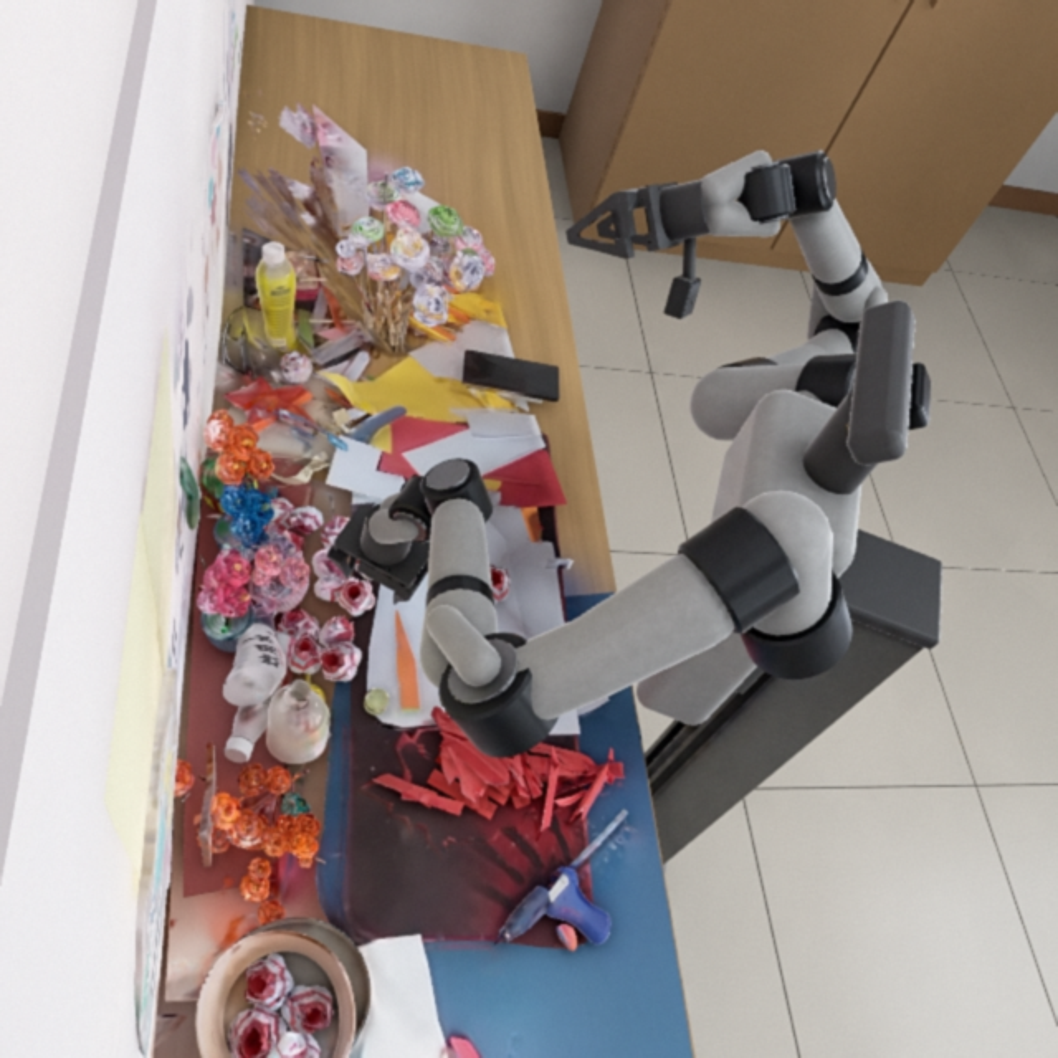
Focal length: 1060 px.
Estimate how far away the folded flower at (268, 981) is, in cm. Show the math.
Actual size ~ 4.8 cm
Opposite edges: (248, 968), (287, 993)
Size in the image = sqrt((287 - 248)**2 + (993 - 968)**2) = 46 px
Distance from the camera = focal length * actual size / size in the image = 1060 * 4.8 / 46 = 110.6 cm
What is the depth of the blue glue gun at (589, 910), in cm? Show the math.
Actual size ~ 9.3 cm
Opposite edges: (554, 871), (609, 932)
Size in the image = sqrt((609 - 554)**2 + (932 - 871)**2) = 82 px
Distance from the camera = focal length * actual size / size in the image = 1060 * 9.3 / 82 = 120.2 cm
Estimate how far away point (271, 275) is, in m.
1.544
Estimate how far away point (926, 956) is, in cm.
219.5
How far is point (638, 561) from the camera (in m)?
2.575
